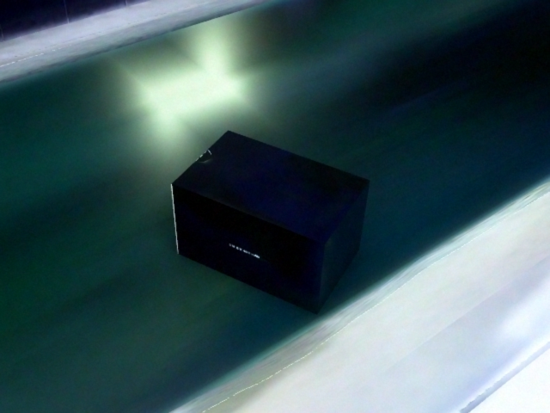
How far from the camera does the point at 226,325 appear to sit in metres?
0.45

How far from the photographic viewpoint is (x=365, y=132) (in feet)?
2.05

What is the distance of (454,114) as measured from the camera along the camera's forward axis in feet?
2.14

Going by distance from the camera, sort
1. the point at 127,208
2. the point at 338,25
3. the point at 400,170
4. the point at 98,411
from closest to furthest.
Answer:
the point at 98,411 < the point at 127,208 < the point at 400,170 < the point at 338,25

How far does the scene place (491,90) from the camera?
685mm

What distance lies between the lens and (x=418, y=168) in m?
0.59

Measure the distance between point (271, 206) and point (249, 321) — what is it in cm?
8.1

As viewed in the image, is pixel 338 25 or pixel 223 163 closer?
pixel 223 163

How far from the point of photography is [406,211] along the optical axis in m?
0.55

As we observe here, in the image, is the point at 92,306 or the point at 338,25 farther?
the point at 338,25

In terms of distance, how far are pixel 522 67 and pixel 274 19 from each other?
0.28 m

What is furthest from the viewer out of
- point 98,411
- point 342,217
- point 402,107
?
point 402,107

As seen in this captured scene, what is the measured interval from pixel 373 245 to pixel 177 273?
14.9 centimetres

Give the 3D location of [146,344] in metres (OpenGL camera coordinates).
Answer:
(-0.084, -0.090, -0.440)

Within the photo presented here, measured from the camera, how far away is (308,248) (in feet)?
1.39

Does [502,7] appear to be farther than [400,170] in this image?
Yes

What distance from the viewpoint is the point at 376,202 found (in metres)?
0.55

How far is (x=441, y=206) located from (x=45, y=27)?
0.48 meters

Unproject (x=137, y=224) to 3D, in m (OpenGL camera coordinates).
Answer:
(-0.107, -0.014, -0.524)

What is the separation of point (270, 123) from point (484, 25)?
1.073ft

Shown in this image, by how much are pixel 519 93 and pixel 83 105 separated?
0.43 meters

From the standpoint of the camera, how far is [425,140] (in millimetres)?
618

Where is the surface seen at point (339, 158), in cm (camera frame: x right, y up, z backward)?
(5.7, 4.2, -59.4)
